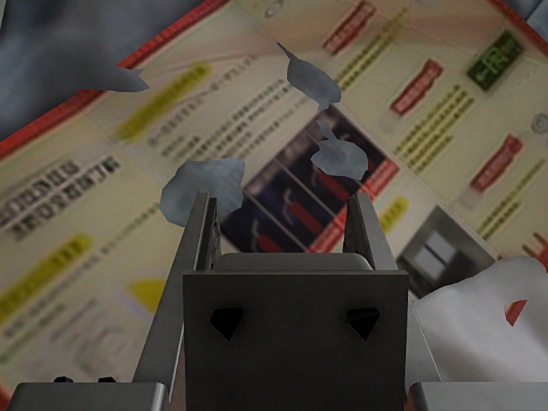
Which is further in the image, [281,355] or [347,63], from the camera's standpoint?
[347,63]

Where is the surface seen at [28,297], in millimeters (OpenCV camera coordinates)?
(-83, 31, 184)

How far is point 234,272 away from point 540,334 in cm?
23.8

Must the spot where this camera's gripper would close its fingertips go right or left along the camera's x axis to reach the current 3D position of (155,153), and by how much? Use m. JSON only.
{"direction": "left", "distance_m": 0.052}

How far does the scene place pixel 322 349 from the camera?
0.066 metres

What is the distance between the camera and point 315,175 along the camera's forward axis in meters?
0.244

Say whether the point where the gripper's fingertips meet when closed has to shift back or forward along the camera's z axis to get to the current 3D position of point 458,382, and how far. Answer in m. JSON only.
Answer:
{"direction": "back", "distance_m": 0.072}

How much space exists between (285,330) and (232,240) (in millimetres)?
158

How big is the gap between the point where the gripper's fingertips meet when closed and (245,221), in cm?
6.0

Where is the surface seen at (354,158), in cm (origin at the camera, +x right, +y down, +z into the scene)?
(3.8, -2.2, 25.1)

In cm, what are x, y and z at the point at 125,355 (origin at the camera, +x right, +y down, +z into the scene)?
(-5.2, 5.2, 18.8)

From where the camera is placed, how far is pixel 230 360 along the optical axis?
0.066m

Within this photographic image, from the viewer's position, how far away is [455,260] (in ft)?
0.829

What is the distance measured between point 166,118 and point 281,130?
0.052m

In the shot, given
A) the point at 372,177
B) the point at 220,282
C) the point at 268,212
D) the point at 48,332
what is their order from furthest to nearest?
the point at 372,177, the point at 268,212, the point at 48,332, the point at 220,282

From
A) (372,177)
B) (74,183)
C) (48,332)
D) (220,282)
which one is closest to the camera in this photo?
(220,282)

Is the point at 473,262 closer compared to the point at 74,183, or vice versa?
the point at 74,183

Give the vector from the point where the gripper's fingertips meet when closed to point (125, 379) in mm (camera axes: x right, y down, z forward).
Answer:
(-53, 52, 17)

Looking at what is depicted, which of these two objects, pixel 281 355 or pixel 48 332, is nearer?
pixel 281 355

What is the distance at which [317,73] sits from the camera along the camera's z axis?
0.260 metres

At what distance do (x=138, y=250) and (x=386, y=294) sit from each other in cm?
15.5

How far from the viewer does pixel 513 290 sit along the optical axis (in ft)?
0.838

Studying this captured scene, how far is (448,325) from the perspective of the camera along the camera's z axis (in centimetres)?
23.3

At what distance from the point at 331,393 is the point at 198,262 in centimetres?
7.4

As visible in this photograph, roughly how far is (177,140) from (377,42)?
11.0 centimetres

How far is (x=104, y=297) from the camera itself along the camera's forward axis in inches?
7.62

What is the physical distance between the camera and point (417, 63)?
264 mm
